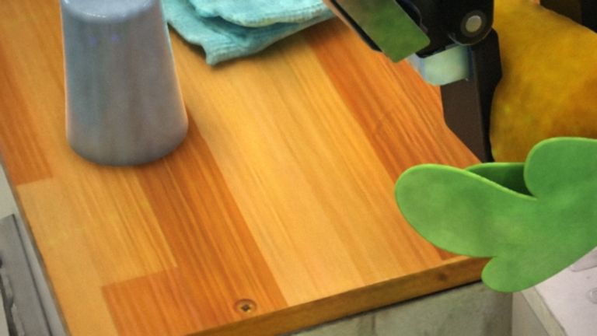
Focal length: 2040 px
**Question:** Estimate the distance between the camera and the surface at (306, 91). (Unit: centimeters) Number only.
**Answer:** 82.8

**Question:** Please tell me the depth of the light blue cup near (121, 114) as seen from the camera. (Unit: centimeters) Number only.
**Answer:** 78.1

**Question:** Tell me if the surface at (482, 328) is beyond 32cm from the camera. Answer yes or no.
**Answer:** Yes

